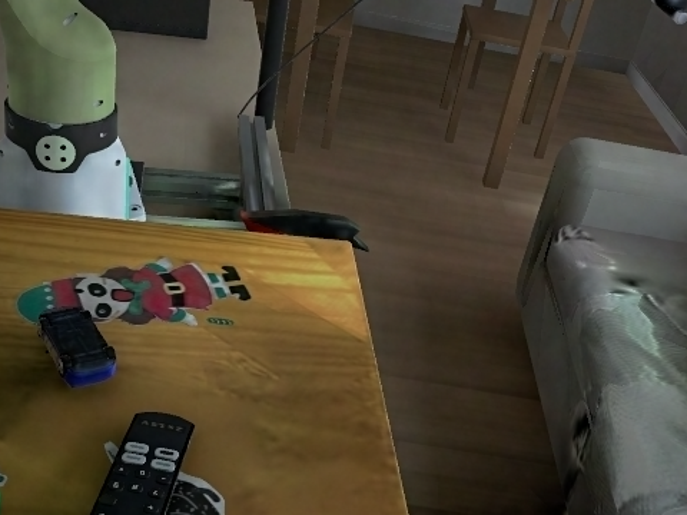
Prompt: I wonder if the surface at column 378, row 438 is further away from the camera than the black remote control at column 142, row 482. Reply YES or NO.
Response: YES

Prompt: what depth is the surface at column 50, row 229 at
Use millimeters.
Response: About 686 millimetres

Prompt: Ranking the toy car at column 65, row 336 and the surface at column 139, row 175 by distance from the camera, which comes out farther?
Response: The surface at column 139, row 175

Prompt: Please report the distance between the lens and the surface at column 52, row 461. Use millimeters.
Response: About 487 millimetres

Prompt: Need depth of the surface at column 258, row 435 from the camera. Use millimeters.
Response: About 532 millimetres

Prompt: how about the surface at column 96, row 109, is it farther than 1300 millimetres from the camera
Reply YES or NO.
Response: NO

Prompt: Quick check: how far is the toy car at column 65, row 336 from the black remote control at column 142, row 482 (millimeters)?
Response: About 125 millimetres

